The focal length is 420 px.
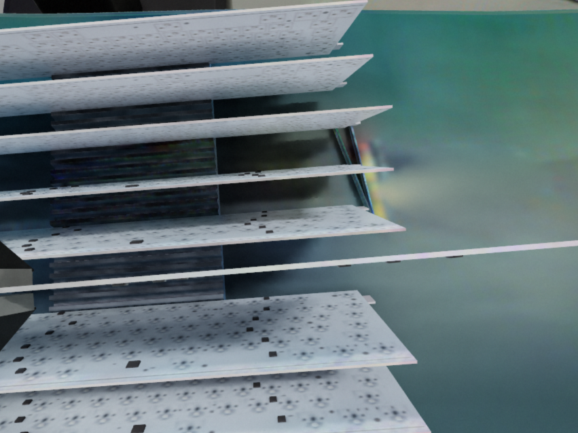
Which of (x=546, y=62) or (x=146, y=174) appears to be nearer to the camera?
(x=146, y=174)

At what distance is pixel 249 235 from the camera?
0.255m

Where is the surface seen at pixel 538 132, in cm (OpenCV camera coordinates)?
(22.9, -7.6, 42.6)

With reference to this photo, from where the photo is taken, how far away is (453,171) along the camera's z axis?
409mm

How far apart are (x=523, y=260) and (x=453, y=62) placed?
7.83 inches

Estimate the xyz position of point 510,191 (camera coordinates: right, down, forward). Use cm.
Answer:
(19.8, -2.0, 40.7)

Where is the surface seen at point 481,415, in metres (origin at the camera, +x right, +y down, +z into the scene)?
(0.158, 0.166, 0.351)

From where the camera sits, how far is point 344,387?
0.265 m

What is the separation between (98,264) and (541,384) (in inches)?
15.18

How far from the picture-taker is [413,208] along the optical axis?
397 millimetres

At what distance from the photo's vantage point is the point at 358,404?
24.6 cm

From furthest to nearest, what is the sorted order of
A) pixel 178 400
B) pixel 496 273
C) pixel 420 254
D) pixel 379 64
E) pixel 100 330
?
pixel 379 64
pixel 496 273
pixel 100 330
pixel 178 400
pixel 420 254

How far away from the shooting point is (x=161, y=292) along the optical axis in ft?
1.103

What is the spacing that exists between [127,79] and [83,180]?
127mm

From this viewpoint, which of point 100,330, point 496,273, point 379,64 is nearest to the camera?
point 100,330

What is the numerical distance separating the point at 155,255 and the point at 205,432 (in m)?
0.164

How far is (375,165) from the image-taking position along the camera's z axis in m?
0.405

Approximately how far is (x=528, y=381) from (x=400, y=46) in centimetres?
32.6

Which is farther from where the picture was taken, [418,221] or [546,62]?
[546,62]

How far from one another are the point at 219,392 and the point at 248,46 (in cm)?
27.3

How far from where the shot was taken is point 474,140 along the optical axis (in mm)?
419

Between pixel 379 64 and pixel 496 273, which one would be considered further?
pixel 379 64

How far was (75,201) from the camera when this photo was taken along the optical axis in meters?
0.351
